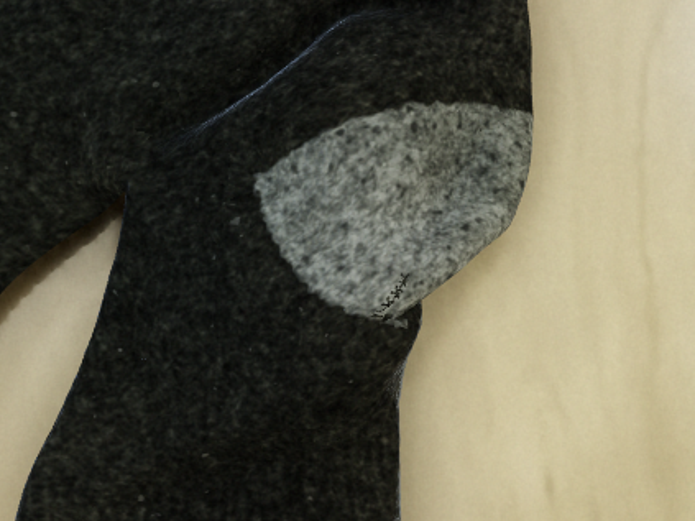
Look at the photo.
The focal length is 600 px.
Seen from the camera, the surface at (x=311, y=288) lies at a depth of 10.3 centimeters.
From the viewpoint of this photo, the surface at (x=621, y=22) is 11.2 centimeters away.
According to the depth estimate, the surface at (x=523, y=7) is 10.6 centimeters from the camera.
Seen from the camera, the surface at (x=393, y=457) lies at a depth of 10.8 centimeters.
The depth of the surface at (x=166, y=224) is 11.4 centimeters.
